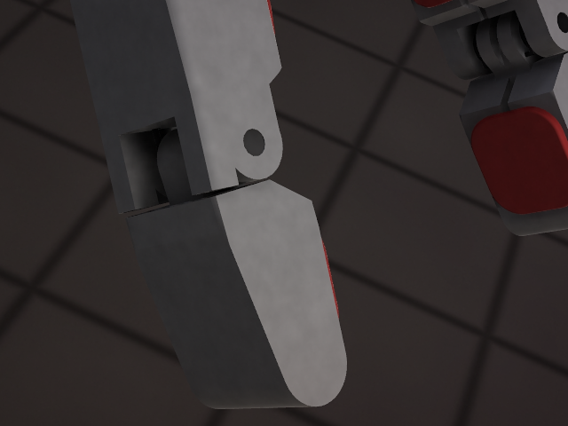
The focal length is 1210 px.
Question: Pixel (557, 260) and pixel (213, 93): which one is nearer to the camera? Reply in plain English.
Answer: Pixel (213, 93) is in front.

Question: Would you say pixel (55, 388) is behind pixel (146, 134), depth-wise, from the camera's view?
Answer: yes

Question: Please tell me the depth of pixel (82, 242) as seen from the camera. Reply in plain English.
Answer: I'd estimate 4.6 feet.

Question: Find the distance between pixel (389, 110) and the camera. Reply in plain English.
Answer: The camera is 5.8 feet from pixel (389, 110).

